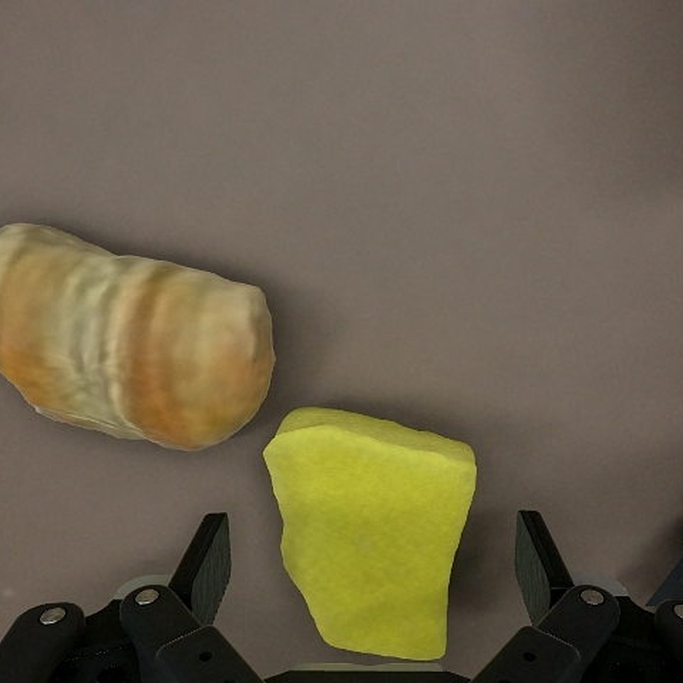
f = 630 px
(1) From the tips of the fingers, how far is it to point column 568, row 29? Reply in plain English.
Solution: Approximately 0.155 m.
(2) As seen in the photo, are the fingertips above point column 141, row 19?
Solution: No.
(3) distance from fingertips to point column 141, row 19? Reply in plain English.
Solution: approx 0.161 m
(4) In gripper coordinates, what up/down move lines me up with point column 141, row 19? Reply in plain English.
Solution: It's 0.147 m up.
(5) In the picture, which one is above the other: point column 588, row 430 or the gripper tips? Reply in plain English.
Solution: Point column 588, row 430 appears above the gripper tips in the picture.
